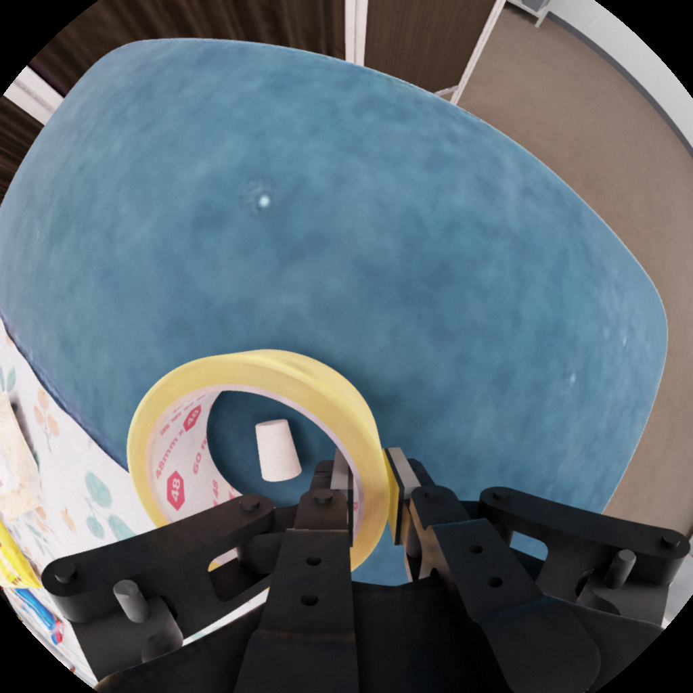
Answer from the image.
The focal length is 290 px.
Between the yellow tape roll at <332, 403> and the small white stopper at <276, 438>, the one that lies farther from the camera is the small white stopper.
The distance between the lens and pixel <336, 484> is 7.9 centimetres.
The range from the camera to pixel <398, 19> is 33.1 centimetres.
Going straight from pixel <379, 51> to pixel <148, 490> covers 79.6 centimetres.
